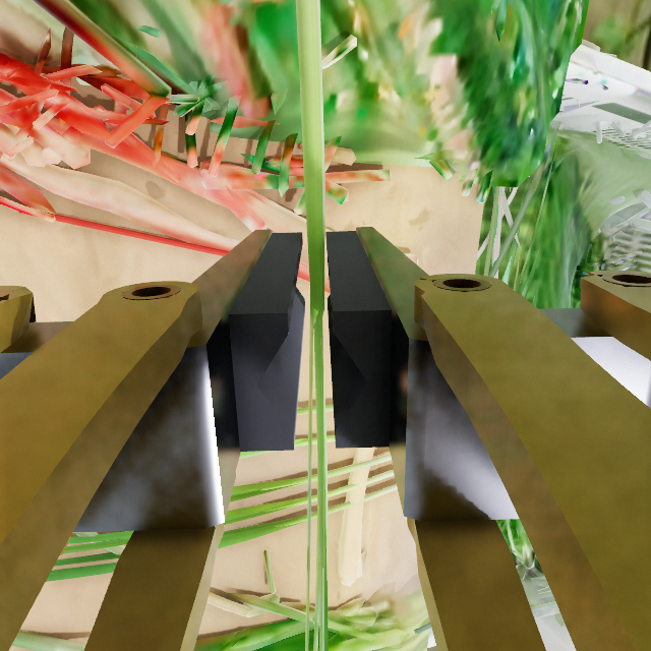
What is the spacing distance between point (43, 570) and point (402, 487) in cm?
4.4

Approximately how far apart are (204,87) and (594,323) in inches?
9.76

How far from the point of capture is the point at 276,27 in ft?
0.755

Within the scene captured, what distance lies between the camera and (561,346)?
0.125ft

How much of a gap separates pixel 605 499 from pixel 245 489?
349 millimetres

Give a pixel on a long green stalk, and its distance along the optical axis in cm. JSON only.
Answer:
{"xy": [313, 212], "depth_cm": 11.7}

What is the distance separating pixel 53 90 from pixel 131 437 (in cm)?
23.5

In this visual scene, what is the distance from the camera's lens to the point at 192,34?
23.8 centimetres

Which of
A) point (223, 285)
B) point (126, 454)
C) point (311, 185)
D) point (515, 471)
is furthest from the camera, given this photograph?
point (311, 185)

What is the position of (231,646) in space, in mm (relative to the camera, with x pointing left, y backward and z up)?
(68, -376, -231)

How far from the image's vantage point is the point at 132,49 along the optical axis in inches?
9.80

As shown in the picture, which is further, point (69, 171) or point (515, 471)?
point (69, 171)

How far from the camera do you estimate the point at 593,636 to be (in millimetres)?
18

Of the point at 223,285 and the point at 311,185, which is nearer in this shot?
the point at 223,285

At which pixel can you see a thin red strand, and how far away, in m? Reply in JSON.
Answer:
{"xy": [79, 222], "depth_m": 0.264}

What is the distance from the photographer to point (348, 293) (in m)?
0.074

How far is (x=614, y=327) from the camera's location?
0.167ft

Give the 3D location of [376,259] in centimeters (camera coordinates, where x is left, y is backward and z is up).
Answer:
(-0.9, -9.2, 1.2)

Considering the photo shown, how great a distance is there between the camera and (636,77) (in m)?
0.496
